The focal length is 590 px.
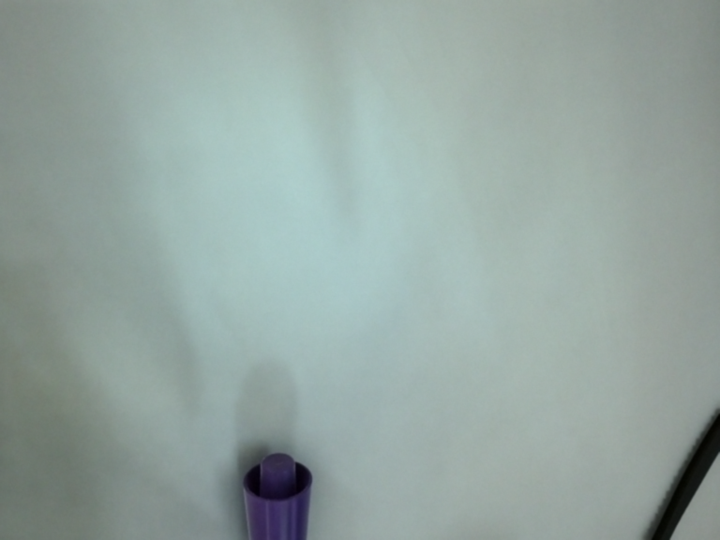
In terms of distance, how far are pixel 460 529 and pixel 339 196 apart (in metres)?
0.137

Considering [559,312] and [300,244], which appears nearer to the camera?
[300,244]

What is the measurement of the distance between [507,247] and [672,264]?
98mm

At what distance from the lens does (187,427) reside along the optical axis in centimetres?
15.3

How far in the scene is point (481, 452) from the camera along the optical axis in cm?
21.5

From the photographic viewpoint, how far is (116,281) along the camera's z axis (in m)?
0.135

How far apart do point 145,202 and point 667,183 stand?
0.198 m

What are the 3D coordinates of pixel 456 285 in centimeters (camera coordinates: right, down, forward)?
(3.1, 0.5, 18.9)

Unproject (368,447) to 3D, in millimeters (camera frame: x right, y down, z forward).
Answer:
(3, 56, 186)

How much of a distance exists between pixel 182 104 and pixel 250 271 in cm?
4.3

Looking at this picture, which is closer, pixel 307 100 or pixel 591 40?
pixel 307 100

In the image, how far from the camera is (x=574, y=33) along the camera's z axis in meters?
0.189

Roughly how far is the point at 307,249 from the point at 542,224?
8.9 cm

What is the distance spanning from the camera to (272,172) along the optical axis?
0.485 feet

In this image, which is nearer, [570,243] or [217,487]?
[217,487]

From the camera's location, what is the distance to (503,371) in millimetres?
211

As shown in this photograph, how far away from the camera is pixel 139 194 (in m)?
0.133

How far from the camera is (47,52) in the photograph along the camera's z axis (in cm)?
11.7

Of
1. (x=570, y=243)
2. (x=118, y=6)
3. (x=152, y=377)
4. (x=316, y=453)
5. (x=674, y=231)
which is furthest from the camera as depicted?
(x=674, y=231)

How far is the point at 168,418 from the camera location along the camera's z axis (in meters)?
0.149

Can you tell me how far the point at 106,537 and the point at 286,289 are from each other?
0.077 metres

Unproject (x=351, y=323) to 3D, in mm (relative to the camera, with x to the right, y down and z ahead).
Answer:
(-3, 16, 171)

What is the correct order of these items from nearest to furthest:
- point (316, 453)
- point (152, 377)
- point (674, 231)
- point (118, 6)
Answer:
1. point (118, 6)
2. point (152, 377)
3. point (316, 453)
4. point (674, 231)
